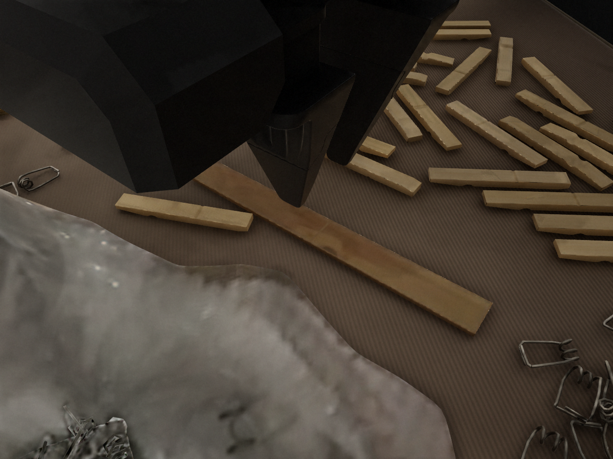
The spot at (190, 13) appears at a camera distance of eight centimetres.
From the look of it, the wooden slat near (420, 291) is twenty centimetres from the camera.
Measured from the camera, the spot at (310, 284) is twenty-one centimetres away.
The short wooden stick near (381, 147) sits twenty-seven centimetres from the camera.
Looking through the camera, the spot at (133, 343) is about seventeen centimetres away.
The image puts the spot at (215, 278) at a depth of eighteen centimetres.
